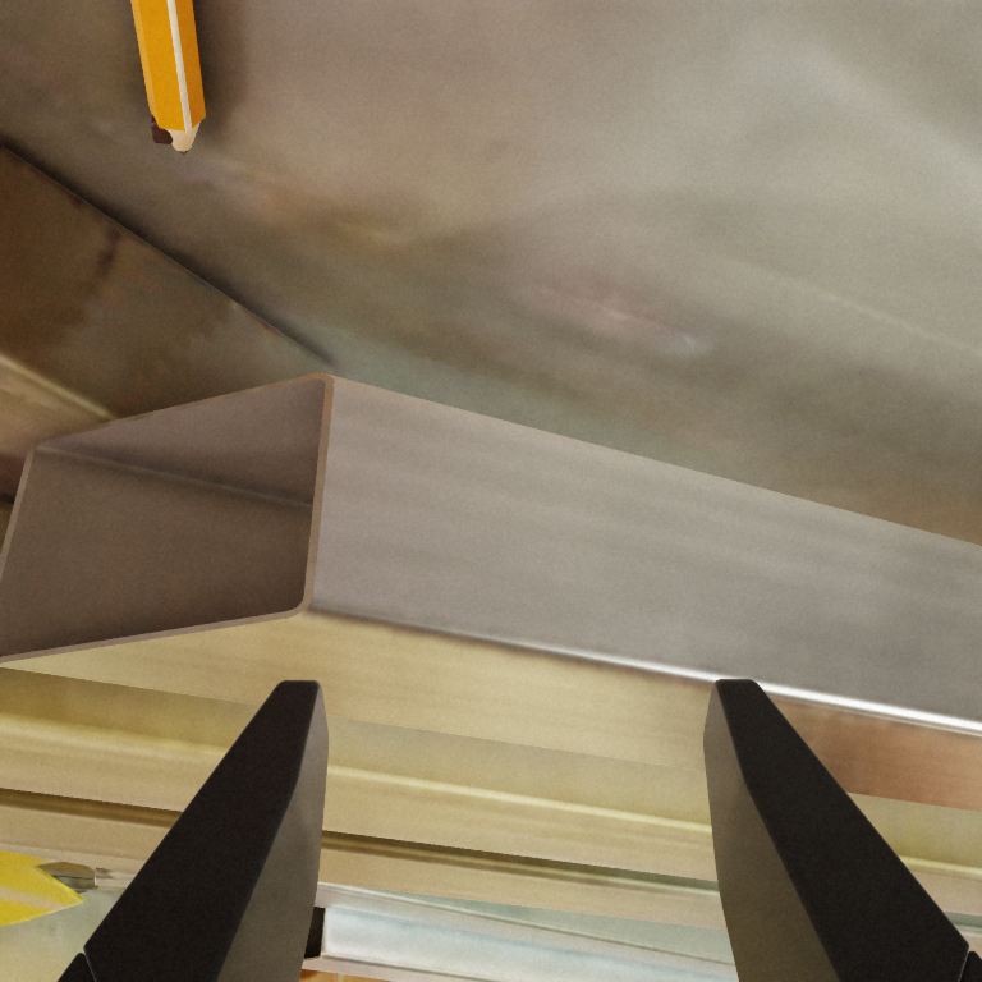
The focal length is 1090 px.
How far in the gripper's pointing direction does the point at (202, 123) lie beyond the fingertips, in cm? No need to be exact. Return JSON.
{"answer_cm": 13}
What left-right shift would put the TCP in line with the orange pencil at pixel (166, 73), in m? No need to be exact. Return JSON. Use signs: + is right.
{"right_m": -0.06}
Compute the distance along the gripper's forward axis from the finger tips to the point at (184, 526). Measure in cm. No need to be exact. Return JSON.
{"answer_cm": 9}
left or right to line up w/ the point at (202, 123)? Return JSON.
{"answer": "left"}
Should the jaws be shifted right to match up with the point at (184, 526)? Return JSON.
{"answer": false}
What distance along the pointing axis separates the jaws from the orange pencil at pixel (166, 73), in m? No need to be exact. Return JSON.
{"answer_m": 0.11}
